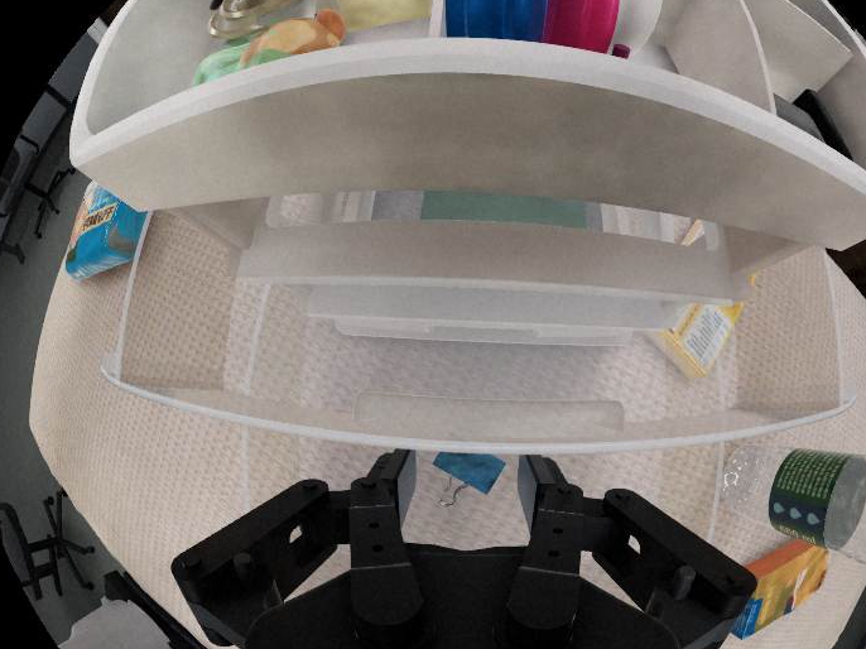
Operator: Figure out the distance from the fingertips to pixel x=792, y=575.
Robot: 355 mm
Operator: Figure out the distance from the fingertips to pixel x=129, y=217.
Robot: 416 mm
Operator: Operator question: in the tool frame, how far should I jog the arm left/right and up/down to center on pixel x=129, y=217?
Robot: left 359 mm / up 184 mm
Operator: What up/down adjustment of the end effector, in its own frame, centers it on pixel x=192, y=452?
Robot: down 46 mm
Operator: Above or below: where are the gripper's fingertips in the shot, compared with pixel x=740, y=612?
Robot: above
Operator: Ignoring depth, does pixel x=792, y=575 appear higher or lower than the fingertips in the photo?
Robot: lower
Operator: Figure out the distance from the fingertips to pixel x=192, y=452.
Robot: 259 mm
